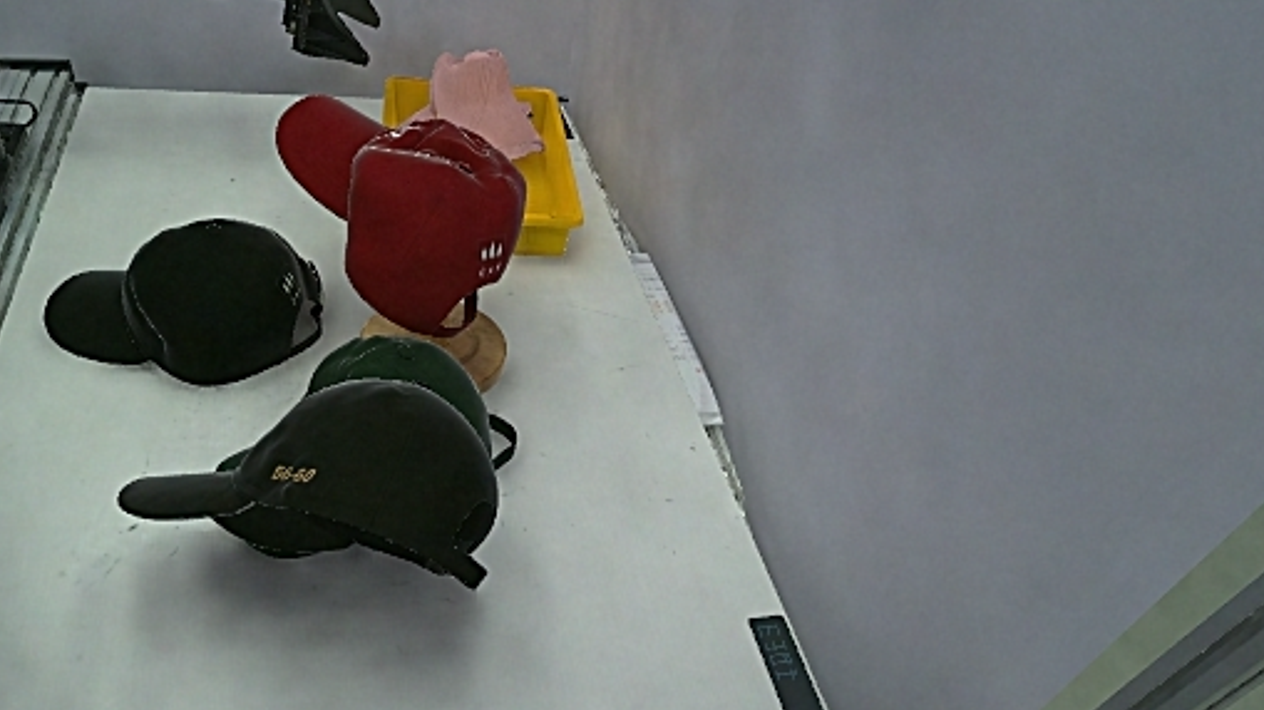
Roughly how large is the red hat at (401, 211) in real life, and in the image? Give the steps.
Real size ≈ 24.2 cm
Endpoints: (278, 150), (508, 265)
Size in pixels = √((508 - 278)² + (265 - 150)²) = 257 px
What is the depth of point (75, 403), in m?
0.82
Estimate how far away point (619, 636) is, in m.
0.72
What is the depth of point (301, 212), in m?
1.09
